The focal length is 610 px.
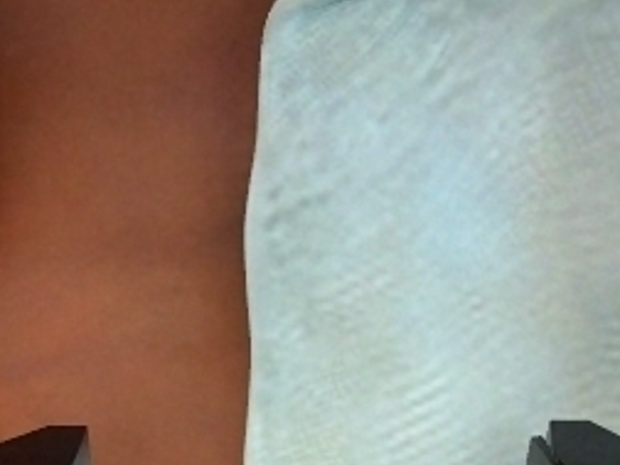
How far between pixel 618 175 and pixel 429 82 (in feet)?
0.098

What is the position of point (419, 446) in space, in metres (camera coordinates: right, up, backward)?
(0.018, -0.035, -0.102)

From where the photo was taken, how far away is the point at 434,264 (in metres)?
0.094

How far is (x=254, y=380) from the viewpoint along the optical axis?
102mm

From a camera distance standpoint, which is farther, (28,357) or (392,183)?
(28,357)

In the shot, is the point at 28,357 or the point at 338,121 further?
the point at 28,357

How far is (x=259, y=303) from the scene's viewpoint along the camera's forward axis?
0.096m

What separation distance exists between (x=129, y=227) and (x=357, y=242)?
4.1 cm

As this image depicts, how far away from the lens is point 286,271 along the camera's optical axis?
95mm

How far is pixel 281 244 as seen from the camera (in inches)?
3.69

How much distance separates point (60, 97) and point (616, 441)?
95 millimetres

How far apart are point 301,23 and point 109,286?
0.056m

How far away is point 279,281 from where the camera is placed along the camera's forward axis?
95 mm

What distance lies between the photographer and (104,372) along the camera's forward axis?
0.362ft

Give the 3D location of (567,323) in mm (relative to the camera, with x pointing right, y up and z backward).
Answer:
(39, -14, -97)

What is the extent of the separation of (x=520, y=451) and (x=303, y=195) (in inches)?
2.15

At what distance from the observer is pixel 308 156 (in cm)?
9.1

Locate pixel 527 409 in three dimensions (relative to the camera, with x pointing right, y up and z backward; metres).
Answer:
(0.034, -0.028, -0.100)

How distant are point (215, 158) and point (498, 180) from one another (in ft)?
0.147

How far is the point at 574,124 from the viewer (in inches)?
3.54
